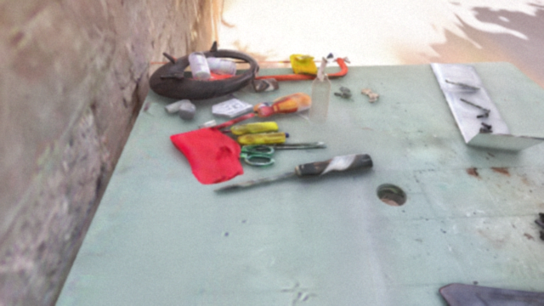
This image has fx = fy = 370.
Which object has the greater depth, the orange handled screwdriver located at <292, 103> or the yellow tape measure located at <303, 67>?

yellow tape measure

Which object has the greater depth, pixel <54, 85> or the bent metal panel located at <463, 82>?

bent metal panel located at <463, 82>

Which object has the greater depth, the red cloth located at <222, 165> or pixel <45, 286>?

red cloth located at <222, 165>

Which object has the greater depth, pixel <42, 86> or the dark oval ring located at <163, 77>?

dark oval ring located at <163, 77>

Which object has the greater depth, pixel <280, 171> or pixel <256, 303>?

pixel <280, 171>

